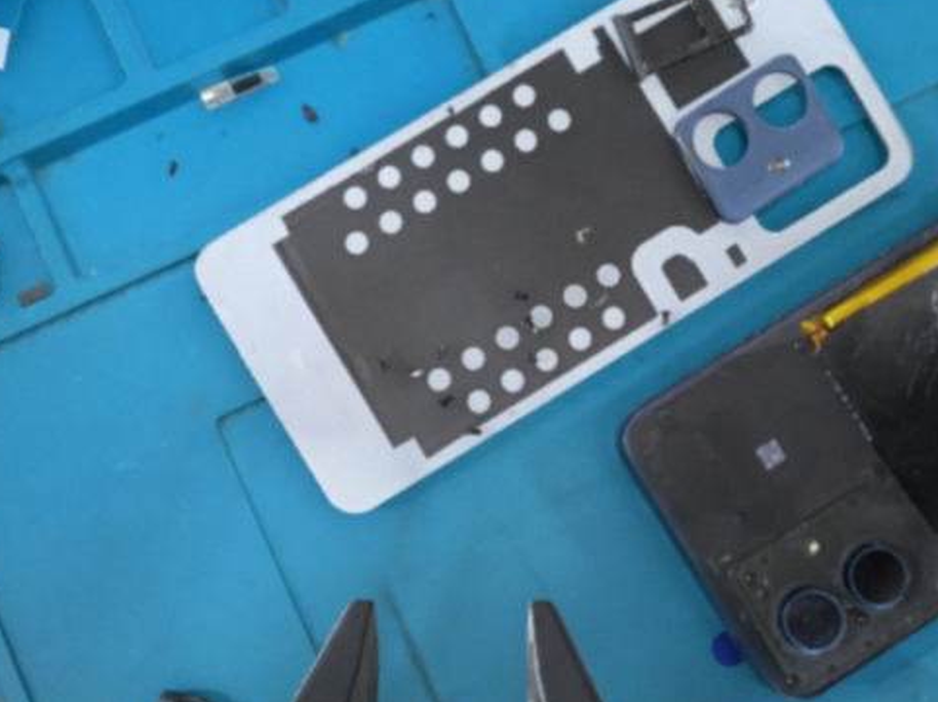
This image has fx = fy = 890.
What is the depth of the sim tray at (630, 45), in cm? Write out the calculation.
True span ≈ 3.2 cm
Opposite edges: (623, 50), (746, 4)
Span in pixels = √((746 − 623)² + (50 − 4)²) = 131 px
Depth = focal length × true span ÷ span in pixels = 890 × 3.2 ÷ 131 = 21.7 cm
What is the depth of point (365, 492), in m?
0.202
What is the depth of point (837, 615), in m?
0.193
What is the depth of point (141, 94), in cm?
20.4
